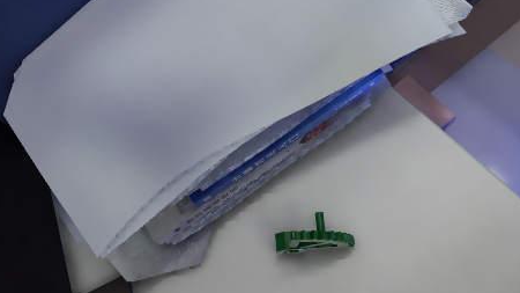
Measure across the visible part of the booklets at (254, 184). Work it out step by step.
True size ≈ 26.2 cm
Edge pixels: (172, 244), (370, 101)
Size in the image = √((370 - 172)² + (244 - 101)²) = 244 px
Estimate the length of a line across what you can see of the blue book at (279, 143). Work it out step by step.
True size ≈ 22.3 cm
Edge pixels: (193, 202), (383, 74)
Size in the image = √((383 - 193)² + (202 - 74)²) = 229 px
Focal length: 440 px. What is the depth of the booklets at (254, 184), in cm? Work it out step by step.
Distance from the camera = focal length × true size / size in the image = 440 × 26.2 / 244 = 47.2 cm
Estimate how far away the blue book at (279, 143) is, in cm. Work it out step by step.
Distance from the camera = focal length × true size / size in the image = 440 × 22.3 / 229 = 42.8 cm
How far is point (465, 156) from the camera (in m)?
0.430
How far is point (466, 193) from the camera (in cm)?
42.0
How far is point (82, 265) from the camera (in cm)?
54.9
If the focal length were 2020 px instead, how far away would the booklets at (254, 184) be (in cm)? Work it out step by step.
Distance from the camera = focal length × true size / size in the image = 2020 × 26.2 / 244 = 216.9 cm
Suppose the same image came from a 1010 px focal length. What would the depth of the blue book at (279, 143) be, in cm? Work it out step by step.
Distance from the camera = focal length × true size / size in the image = 1010 × 22.3 / 229 = 98.4 cm
